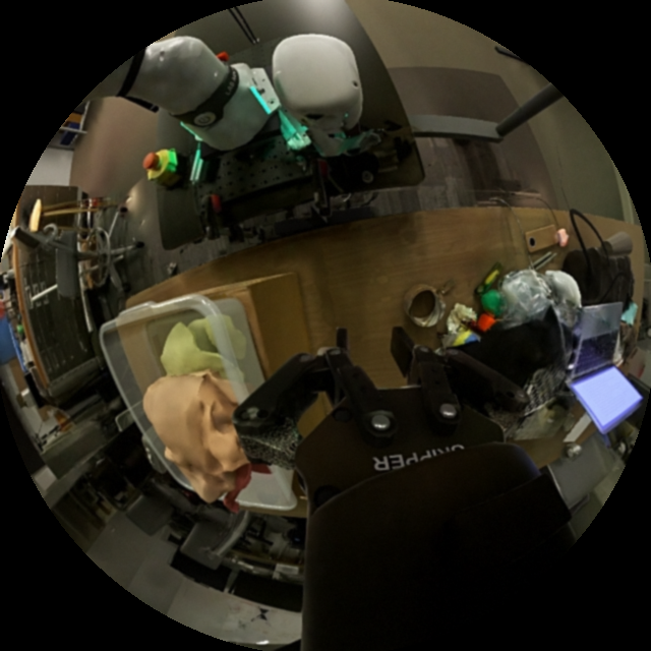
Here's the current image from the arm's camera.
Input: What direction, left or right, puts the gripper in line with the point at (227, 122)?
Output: Left.
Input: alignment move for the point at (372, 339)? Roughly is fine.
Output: 8 cm right, 17 cm down.
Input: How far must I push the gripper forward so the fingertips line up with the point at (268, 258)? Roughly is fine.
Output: 39 cm.
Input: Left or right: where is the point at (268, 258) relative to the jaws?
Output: Left.
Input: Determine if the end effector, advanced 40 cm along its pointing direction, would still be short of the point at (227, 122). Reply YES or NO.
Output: NO.
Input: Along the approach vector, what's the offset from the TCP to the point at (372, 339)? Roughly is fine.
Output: 35 cm.
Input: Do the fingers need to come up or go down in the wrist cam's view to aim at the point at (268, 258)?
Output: Up.
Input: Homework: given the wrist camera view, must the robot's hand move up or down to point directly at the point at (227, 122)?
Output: Up.
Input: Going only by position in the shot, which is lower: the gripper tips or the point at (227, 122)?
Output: The gripper tips.
